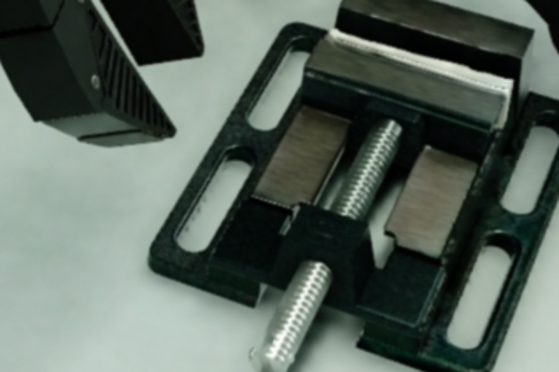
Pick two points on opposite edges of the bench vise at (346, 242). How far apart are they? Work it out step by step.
True size ~ 13.9 cm
Edges: (204, 157), (505, 338)
Apparent size = sqrt((505 - 204)**2 + (338 - 157)**2) = 351 px
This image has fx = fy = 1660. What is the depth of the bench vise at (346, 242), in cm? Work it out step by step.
Distance from the camera = focal length * true size / apparent size = 1660 * 13.9 / 351 = 65.7 cm
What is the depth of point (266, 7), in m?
0.75
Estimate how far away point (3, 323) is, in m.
0.62
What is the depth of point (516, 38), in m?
0.67
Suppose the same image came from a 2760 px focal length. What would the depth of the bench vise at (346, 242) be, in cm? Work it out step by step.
Distance from the camera = focal length * true size / apparent size = 2760 * 13.9 / 351 = 109.3 cm
